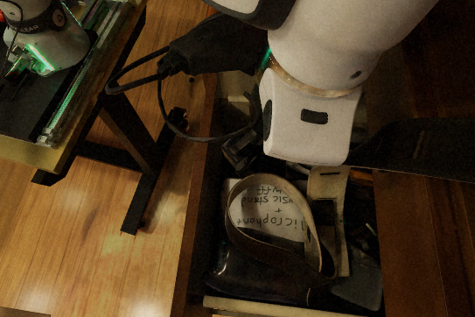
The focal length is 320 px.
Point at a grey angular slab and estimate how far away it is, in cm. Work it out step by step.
Pixel: (366, 296)
Edges: (352, 302), (369, 256)
Size in the image = sqrt((369 - 352)^2 + (302 - 256)^2) = 49 px
Physical size: about 5.9 cm
Depth = focal length * physical size / size in the image = 320 * 5.9 / 49 = 38.5 cm
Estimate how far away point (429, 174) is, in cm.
25.4
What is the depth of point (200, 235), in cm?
42.2
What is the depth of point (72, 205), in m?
1.489
